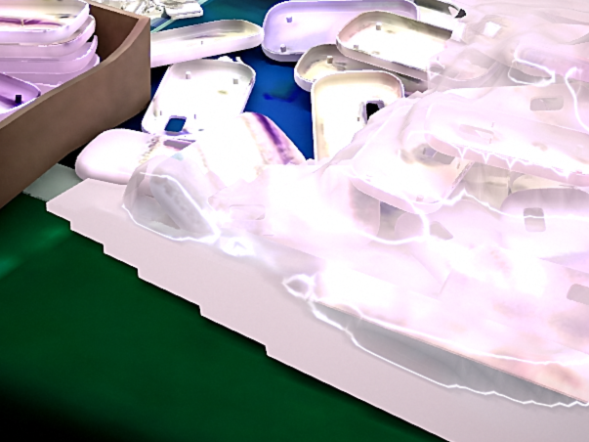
Between the loose plastic shell at x=252, y=34 and the spot at x=122, y=363, the distance is 0.313 m.
The depth at the loose plastic shell at x=252, y=34 is 1.037 m.
Between the loose white clip at x=195, y=7 and the spot at x=25, y=408, the one that comes first in depth is the spot at x=25, y=408.
From the viewpoint of this photo, the spot at x=159, y=412 is 0.746 m away.
As the crow flies, the spot at x=159, y=412 to the loose white clip at x=195, y=7 is 0.383 m.
The distance from the camera to the spot at x=94, y=423 is 0.739 m.
